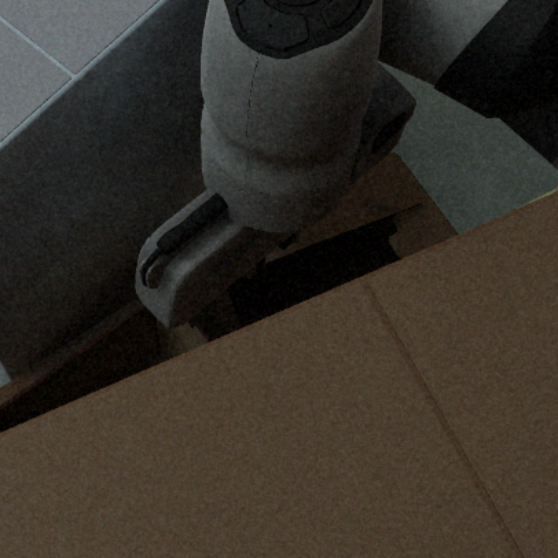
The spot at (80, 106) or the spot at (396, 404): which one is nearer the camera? the spot at (396, 404)
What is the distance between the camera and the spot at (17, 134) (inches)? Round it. Depth: 22 in.
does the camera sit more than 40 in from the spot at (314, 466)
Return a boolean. false
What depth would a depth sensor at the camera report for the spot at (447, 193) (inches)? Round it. Estimated at 41 in.
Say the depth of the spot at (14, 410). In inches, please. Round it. Roughly 33 in from the viewpoint.
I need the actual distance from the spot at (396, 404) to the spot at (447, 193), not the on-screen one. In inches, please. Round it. I get 25 in.
